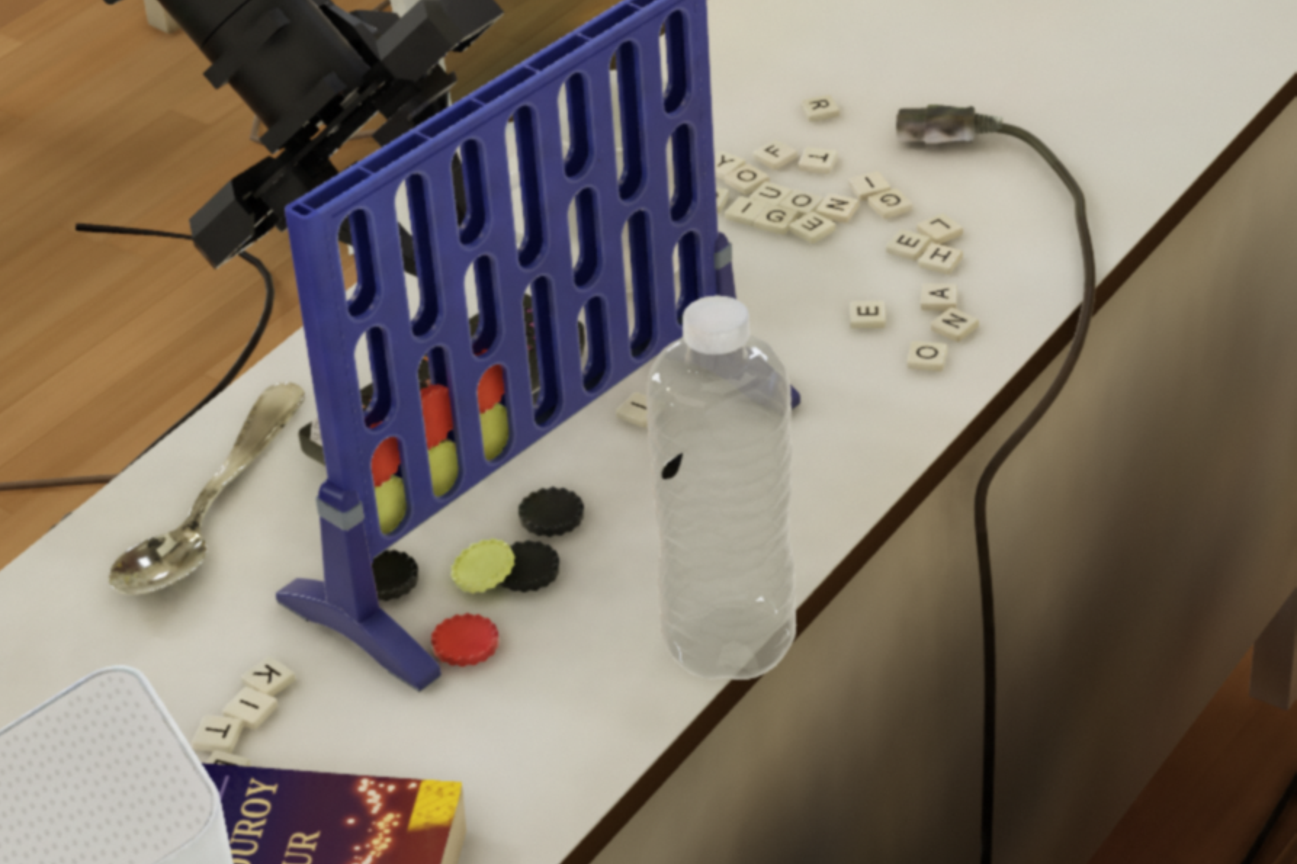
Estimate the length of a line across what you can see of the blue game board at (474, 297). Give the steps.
Actual size ~ 30.3 cm
Edge pixels: (315, 502), (707, 0)
Size in the image = sqrt((707 - 315)**2 + (502 - 0)**2) = 637 px
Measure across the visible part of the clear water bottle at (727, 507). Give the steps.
Actual size ~ 6.0 cm
Edge pixels: (655, 510), (789, 505)
Size in the image = sqrt((789 - 655)**2 + (510 - 505)**2) = 134 px
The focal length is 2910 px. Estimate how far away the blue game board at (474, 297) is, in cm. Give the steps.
Depth = focal length * actual size / size in the image = 2910 * 30.3 / 637 = 138.4 cm
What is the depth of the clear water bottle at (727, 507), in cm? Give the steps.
Depth = focal length * actual size / size in the image = 2910 * 6.0 / 134 = 130.3 cm
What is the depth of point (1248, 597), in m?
2.008
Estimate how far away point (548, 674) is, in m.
1.366
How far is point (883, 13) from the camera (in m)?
1.812
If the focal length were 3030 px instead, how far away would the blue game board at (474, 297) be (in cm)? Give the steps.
Depth = focal length * actual size / size in the image = 3030 * 30.3 / 637 = 144.1 cm
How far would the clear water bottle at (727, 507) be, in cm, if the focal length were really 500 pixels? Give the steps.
Depth = focal length * actual size / size in the image = 500 * 6.0 / 134 = 22.4 cm
